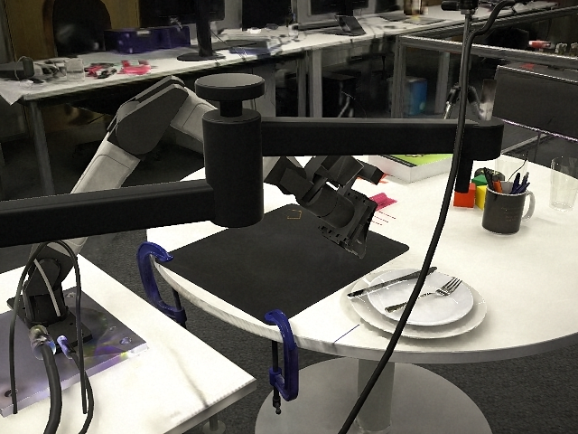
camera range to the blue clamp at (144, 268): 4.6 ft.
Euclidean distance the empty clear glass at (563, 196) to the blue clamp at (144, 268): 3.3 ft.
the surface at (372, 278) vs the empty clear glass at (563, 196) nearer: The surface at (372, 278).
